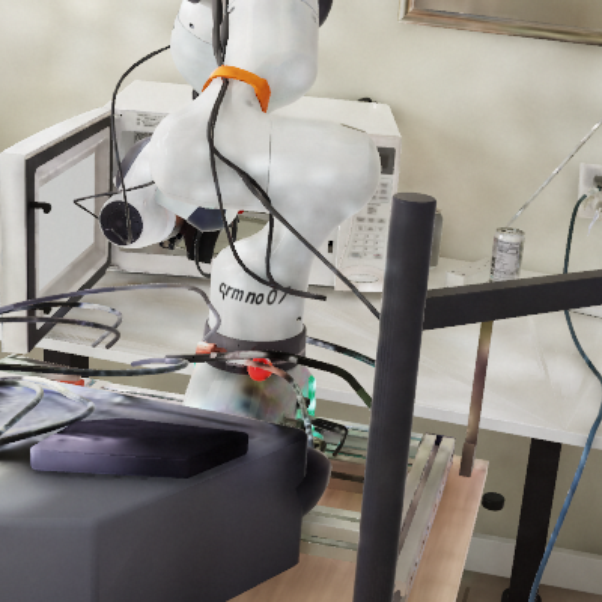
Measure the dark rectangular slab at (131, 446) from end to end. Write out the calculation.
True span ~ 18.1 cm
Endpoints: (40, 442), (246, 453)
Span in the image = sqrt((246 - 40)**2 + (453 - 442)**2) = 206 px
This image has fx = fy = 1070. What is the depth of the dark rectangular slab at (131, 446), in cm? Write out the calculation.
Depth = focal length * true span / span in the image = 1070 * 18.1 / 206 = 94.0 cm
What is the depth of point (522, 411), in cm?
157.4
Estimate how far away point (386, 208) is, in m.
1.928
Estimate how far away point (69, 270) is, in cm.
173.4
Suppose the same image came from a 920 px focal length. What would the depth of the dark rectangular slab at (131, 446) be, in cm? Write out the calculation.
Depth = focal length * true span / span in the image = 920 * 18.1 / 206 = 80.8 cm
